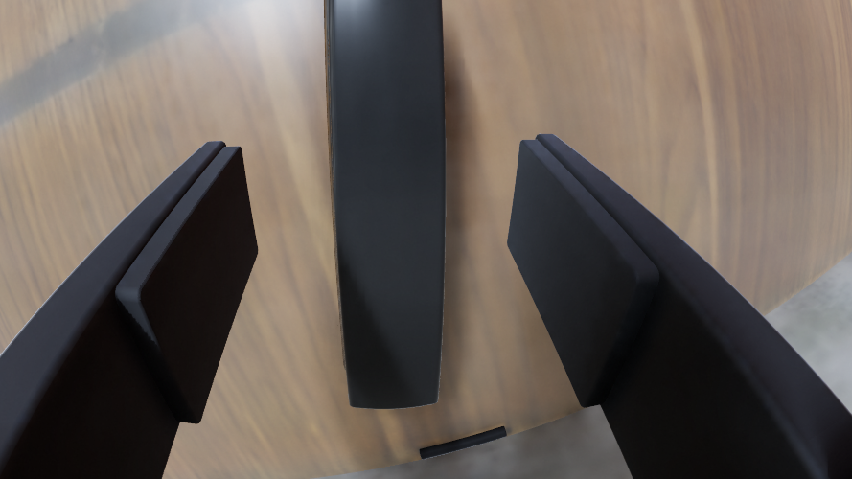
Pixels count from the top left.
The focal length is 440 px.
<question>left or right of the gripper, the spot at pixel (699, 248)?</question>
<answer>right</answer>
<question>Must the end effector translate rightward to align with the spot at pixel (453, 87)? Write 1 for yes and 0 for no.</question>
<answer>1</answer>
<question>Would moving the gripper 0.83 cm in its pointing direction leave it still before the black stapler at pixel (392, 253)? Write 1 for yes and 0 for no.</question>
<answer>1</answer>
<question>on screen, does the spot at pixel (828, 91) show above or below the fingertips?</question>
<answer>above</answer>
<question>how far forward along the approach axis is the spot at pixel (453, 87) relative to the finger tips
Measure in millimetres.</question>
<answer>80 mm</answer>
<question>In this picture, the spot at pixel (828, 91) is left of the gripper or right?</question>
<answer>right</answer>
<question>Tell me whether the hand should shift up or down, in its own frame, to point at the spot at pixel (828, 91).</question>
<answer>up</answer>
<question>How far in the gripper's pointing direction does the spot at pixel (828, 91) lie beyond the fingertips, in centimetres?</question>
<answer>8 cm</answer>
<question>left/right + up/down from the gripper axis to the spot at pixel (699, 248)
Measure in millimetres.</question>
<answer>right by 151 mm, down by 64 mm</answer>
